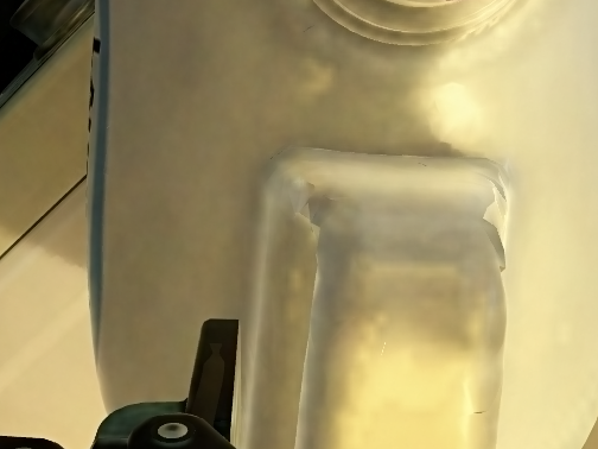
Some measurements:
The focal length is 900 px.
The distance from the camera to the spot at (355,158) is 20 centimetres.
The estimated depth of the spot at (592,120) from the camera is 22 centimetres.
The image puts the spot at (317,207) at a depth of 18 centimetres.
